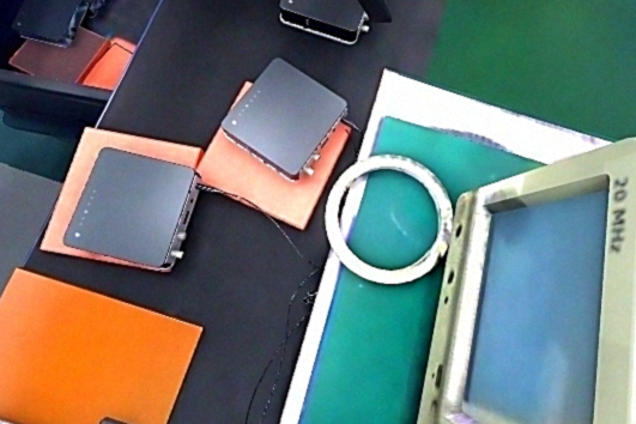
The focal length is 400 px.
Operator: Any idea how wide the dark grey box seen at column 110, row 204 is? Roughly is fine.
Robot: 0.11m.
Operator: Tell me how far into the scene the dark grey box seen at column 110, row 204 sits, measured from the camera. Roughly is fine.
Robot: 0.42m.
